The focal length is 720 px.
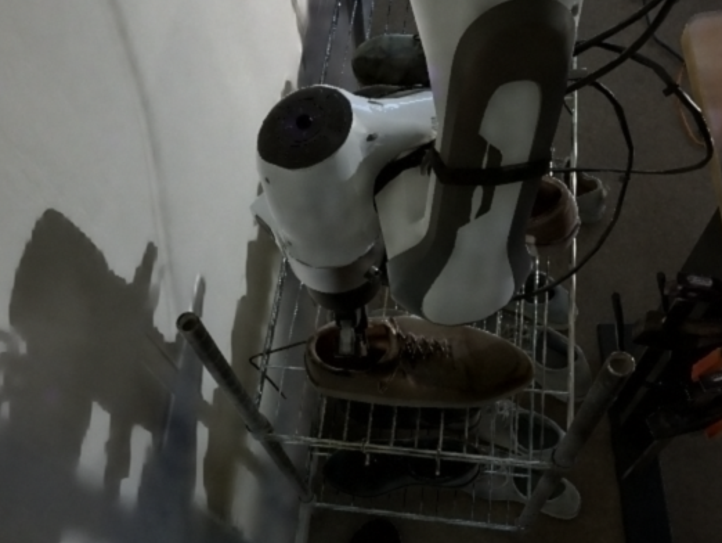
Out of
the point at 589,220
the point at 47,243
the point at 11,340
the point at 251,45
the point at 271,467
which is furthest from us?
the point at 589,220

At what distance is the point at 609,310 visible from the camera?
62.02 inches

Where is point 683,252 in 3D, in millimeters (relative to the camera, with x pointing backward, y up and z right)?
(-1627, 39, 707)

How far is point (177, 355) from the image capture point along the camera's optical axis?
73.1 centimetres

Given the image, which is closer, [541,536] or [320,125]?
[320,125]

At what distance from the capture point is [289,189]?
1.652 ft

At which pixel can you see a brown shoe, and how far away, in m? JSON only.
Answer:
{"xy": [437, 363], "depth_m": 0.852}

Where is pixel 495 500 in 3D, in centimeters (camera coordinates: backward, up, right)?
(-139.9, -44.9, 26.3)

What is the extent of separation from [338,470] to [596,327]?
0.632 m

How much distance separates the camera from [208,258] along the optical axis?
815 mm

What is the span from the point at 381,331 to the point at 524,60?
1.962 ft

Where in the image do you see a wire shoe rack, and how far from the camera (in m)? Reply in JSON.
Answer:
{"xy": [616, 360], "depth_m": 0.616}

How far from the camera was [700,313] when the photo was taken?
0.963m

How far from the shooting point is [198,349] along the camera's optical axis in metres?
0.679

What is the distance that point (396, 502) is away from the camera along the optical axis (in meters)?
1.414

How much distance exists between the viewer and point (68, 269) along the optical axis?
51.6 cm

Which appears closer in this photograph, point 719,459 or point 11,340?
point 11,340

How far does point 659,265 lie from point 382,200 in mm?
1259

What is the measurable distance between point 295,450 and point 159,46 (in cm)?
83.3
